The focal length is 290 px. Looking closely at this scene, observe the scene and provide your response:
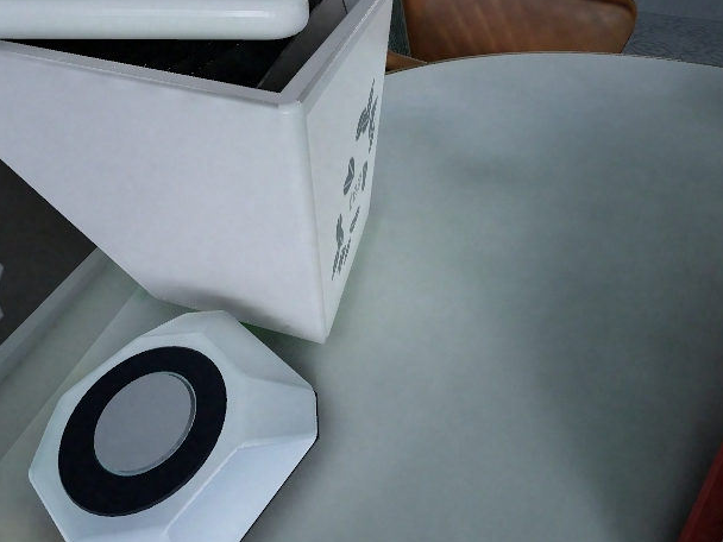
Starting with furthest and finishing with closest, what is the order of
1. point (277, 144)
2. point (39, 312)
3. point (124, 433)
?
point (39, 312) > point (124, 433) > point (277, 144)

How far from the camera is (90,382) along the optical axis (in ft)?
0.220

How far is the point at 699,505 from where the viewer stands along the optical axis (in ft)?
0.260

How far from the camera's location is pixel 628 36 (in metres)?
0.664

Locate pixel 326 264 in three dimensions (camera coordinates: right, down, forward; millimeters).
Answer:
(-9, -2, 72)

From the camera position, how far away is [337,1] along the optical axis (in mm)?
71

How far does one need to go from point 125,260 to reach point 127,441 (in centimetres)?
5.1

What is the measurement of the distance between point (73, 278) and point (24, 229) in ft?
0.073

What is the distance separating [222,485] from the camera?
0.061 meters

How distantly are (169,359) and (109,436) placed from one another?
0.058 feet

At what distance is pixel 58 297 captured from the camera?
10.3 centimetres

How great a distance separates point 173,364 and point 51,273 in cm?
7.2

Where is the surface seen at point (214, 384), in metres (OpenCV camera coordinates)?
(-0.035, 0.027, 0.068)

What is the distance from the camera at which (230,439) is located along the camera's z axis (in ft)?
0.205

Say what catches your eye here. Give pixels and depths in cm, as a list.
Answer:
- white call button (113,489): 5.6 cm

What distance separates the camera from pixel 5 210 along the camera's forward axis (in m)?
0.086

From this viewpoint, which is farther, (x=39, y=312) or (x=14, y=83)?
(x=39, y=312)
